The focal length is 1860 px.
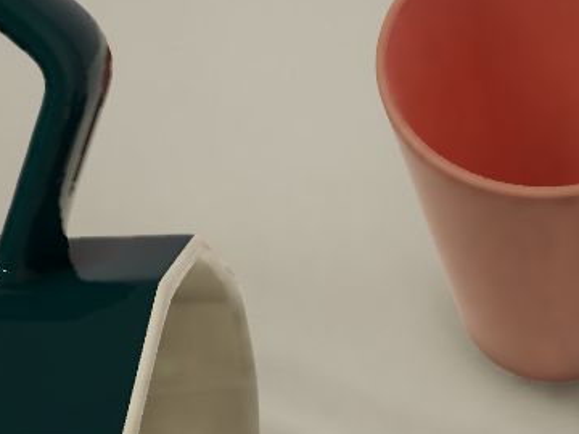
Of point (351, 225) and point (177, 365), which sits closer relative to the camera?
point (177, 365)

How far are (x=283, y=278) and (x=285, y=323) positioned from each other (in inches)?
0.65

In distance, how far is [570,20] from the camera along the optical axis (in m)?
0.520

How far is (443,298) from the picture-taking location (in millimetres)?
585

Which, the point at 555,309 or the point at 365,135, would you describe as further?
the point at 365,135

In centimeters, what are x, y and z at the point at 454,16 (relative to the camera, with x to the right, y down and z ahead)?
(4.5, -5.5, 50.9)

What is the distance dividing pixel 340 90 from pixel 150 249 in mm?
417

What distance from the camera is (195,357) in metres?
0.259

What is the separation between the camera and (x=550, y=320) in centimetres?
51.8

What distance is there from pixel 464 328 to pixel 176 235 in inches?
14.21

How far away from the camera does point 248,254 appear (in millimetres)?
604

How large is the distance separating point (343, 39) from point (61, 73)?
1.460ft

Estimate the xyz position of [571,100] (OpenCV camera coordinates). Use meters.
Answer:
(0.083, -0.034, 0.546)

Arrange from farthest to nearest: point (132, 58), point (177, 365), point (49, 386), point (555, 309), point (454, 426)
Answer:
point (132, 58) → point (454, 426) → point (555, 309) → point (177, 365) → point (49, 386)

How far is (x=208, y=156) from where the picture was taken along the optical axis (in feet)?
2.056

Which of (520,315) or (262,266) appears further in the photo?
(262,266)

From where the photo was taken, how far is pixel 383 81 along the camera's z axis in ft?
1.553

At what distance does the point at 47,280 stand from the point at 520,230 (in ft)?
0.888

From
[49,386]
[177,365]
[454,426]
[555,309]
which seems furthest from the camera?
[454,426]

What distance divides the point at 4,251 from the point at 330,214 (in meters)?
0.398

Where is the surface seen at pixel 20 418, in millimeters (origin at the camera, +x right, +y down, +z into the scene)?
(-28, 21, 196)

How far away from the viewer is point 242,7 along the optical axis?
65.9 centimetres

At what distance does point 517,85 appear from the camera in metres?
0.541
